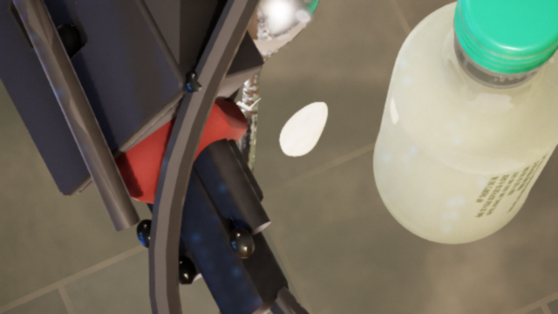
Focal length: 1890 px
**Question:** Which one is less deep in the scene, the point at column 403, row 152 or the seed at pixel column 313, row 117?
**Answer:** The point at column 403, row 152

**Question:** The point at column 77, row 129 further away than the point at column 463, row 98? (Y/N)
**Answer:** N

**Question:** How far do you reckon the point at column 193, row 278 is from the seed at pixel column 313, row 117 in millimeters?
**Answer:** Approximately 281 millimetres

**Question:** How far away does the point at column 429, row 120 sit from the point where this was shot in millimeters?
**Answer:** Approximately 484 millimetres

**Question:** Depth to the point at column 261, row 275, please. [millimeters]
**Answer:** Approximately 306 millimetres

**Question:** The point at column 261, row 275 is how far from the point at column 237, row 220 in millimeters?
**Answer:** Approximately 10 millimetres

